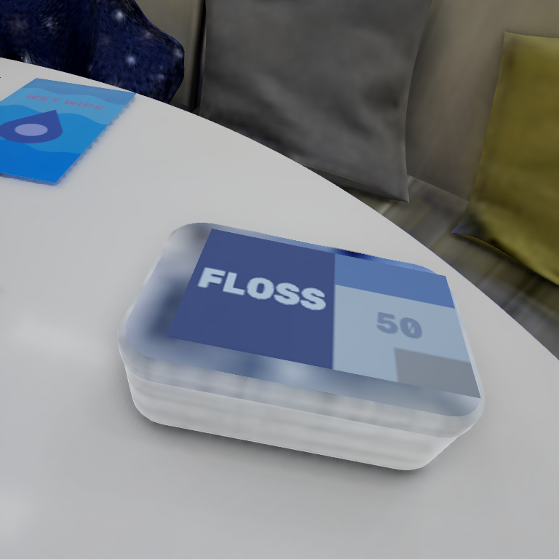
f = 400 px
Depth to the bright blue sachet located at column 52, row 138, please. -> 21.1cm.
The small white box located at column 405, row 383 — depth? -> 9.6cm.
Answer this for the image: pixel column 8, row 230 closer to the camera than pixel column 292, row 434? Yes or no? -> No.
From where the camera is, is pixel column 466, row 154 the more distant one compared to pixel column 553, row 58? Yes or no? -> Yes.
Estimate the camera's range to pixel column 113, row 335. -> 13.2cm.
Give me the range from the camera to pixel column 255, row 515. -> 10.0cm.
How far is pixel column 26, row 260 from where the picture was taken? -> 15.0cm.
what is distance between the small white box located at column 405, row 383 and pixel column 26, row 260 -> 14.1cm.
